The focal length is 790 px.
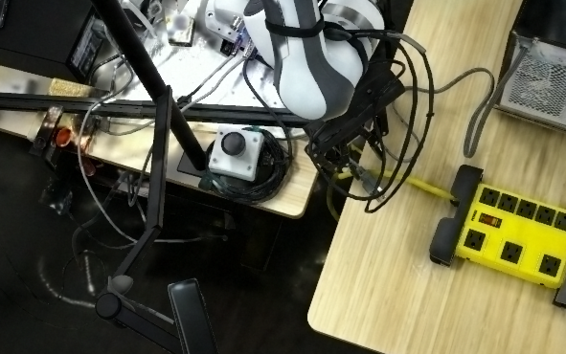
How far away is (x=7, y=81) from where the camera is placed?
1.49 meters

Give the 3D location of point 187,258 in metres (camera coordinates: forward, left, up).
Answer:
(2.212, 0.270, -0.231)

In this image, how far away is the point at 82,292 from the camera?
221.4 cm

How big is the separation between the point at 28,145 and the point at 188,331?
1744mm

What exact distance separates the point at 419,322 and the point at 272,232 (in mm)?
909

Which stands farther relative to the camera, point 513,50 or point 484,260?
point 484,260

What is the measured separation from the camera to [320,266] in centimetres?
215.5

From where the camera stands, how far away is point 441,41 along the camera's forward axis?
139.2cm

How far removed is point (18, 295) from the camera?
223.6 centimetres

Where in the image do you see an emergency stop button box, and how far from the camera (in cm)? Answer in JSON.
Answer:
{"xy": [244, 159], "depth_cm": 127.1}

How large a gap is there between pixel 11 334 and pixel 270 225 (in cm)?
80.7

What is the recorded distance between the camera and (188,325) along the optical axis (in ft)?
2.73

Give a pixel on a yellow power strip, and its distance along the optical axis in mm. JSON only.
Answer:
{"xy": [556, 239], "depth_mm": 1196}

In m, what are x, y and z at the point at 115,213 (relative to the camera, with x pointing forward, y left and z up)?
(2.290, 0.491, -0.108)

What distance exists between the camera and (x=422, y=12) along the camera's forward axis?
4.653 feet

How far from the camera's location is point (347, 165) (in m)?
1.22

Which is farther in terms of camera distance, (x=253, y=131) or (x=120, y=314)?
(x=253, y=131)

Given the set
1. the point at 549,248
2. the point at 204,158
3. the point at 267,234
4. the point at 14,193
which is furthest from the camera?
the point at 14,193

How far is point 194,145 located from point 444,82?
44.3 cm

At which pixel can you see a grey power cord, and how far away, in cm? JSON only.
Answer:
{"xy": [474, 117], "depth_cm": 127.5}
